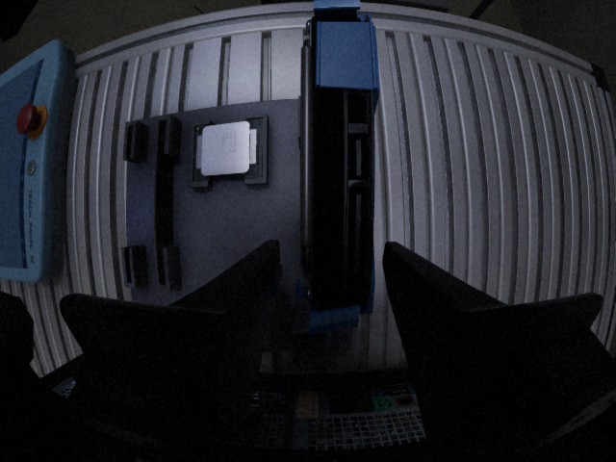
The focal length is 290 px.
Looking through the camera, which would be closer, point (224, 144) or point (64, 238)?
point (224, 144)

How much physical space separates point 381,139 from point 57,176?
0.337 metres

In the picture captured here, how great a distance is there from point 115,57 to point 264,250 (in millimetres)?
317

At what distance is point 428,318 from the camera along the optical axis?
0.072m

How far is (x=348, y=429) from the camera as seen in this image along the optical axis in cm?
22.1

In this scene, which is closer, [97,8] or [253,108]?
[253,108]

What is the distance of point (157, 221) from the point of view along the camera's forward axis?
0.204 meters

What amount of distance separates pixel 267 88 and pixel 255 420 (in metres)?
0.305

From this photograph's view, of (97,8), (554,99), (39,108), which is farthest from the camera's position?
(97,8)

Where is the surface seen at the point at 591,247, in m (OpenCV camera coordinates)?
(0.355, 0.021, 0.232)

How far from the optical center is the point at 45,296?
24.6 cm

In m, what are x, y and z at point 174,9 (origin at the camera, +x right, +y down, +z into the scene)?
(-0.563, -0.937, 0.860)

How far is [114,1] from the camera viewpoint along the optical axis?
0.856 m

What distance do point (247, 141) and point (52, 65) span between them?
27.2 cm

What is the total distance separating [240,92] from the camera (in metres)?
0.231

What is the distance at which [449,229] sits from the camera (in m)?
0.246

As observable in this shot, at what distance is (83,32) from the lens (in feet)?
2.837

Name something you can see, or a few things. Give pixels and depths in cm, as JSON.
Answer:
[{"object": "hard disk", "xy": [332, 218], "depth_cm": 8.6}, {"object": "silver processor chip", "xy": [237, 155], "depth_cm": 21.5}]
